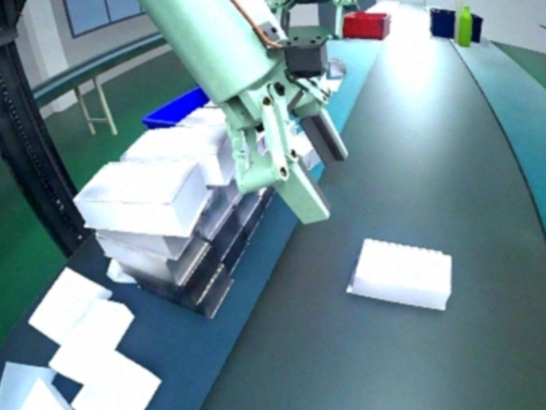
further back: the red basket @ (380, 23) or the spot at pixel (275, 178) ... red basket @ (380, 23)
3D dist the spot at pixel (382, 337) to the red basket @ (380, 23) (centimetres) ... 140.4
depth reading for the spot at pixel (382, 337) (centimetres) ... 26.7
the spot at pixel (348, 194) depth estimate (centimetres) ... 43.7
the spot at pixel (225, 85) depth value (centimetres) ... 16.9
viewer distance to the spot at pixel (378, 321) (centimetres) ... 28.2
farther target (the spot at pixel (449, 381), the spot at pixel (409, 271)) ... spot at pixel (409, 271)
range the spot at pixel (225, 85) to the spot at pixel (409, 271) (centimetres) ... 24.4
